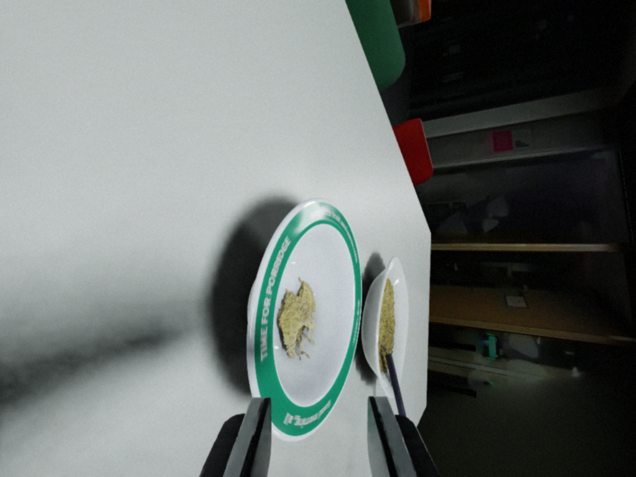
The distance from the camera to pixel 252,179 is 21 centimeters.
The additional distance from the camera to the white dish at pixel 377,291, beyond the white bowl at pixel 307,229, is 23 centimeters.
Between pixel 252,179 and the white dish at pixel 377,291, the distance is 27 centimeters.
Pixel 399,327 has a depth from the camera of 54 centimeters.
